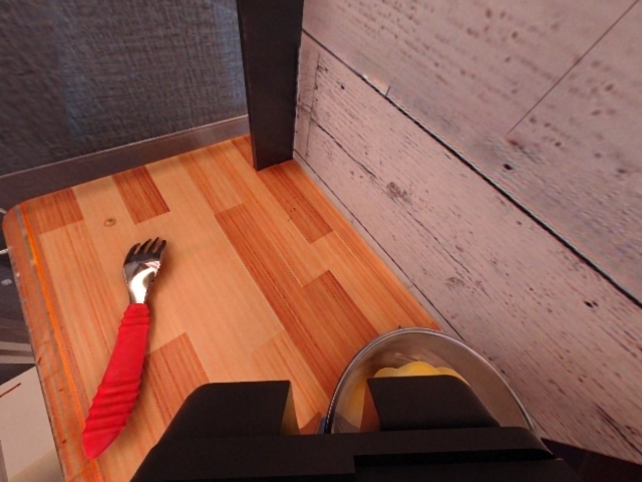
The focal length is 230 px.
Find the depth of the spot at (473,215).
Answer: 13.0 centimetres
Find the real distance, not the image one, between the spot at (473,215) and the fork seen at (111,403).
Answer: 23.7 centimetres
Looking at this photo, is the fork seen at (111,403) farther from the camera than the spot at (132,141)? Write 1 for yes and 0 for no.
Answer: 0
